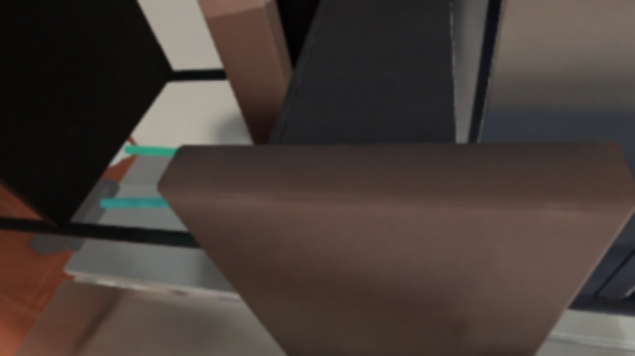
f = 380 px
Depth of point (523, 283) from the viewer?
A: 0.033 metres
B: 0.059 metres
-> B
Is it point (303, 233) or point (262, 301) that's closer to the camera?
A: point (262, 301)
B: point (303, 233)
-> B
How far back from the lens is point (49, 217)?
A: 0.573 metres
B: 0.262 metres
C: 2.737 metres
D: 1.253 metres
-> A
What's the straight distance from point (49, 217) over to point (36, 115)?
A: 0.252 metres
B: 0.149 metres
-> B
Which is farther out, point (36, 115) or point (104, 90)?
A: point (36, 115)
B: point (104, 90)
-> B
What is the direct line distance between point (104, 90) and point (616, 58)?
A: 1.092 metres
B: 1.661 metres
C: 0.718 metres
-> C
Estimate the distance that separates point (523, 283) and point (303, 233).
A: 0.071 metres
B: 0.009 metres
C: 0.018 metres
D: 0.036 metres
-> D
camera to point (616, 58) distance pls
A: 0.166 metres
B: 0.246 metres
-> A
